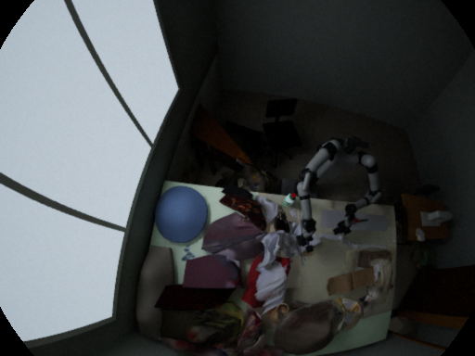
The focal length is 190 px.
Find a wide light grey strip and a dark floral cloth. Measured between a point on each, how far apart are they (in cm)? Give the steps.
Wide light grey strip: at (375, 220), depth: about 131.2 cm
Dark floral cloth: at (244, 203), depth: about 133.1 cm
Difference across the image: about 119.1 cm
Depth difference = 133.1 - 131.2 = 1.9 cm
Distance = sqrt(difference across the image^2 + depth difference^2) = sqrt(119.1^2 + 1.9^2) = 119.1 cm
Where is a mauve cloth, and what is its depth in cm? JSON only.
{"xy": [231, 273], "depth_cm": 105.9}
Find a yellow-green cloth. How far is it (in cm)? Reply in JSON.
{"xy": [236, 311], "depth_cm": 96.6}
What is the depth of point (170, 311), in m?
0.95
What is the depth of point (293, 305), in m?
1.06
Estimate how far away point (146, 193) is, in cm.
122.8
